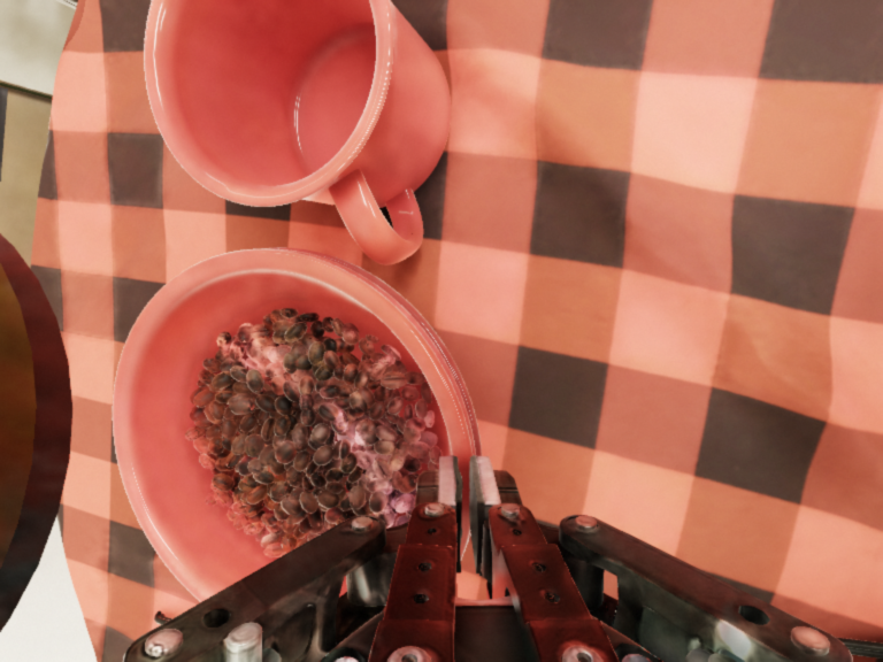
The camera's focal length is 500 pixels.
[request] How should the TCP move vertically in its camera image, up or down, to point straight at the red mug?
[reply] up
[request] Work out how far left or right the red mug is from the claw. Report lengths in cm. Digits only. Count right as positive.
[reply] -7.3
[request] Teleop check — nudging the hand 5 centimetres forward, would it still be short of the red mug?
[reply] Yes.
